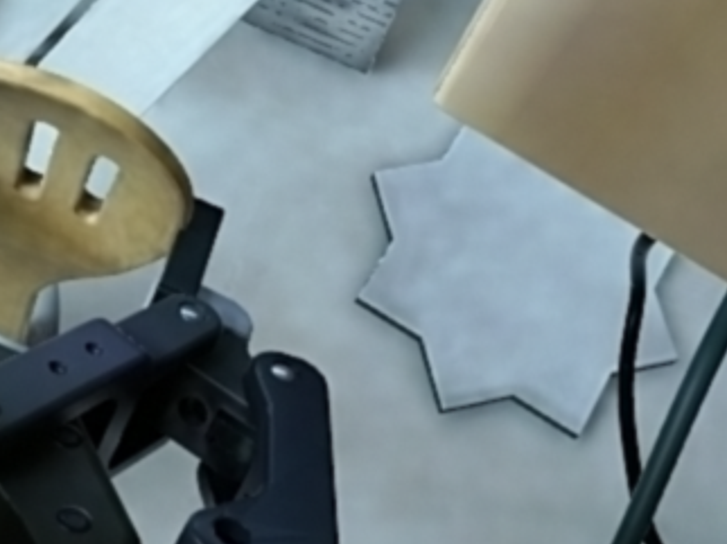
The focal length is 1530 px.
**Question:** For this image, is the camera closer to the white turner at pixel (5, 23) or not, when compared with the wooden spoon at pixel (1, 238)? Reply YES or NO.
**Answer:** NO

**Question:** What's the depth to the spot at pixel (314, 477)? A rough figure will do. Answer in a sentence.
**Answer:** It's about 24 centimeters away.

**Question:** Is the spot at pixel (41, 242) farther from the camera than the spot at pixel (242, 457), or is it the other way around? Tell me briefly.
**Answer:** The spot at pixel (41, 242), I'd say.

**Question:** Let me check the distance from the white turner at pixel (5, 23) to the wooden spoon at pixel (1, 238). A rough figure will do. Tell me briefly.
**Answer:** Straight line: 11 centimeters.

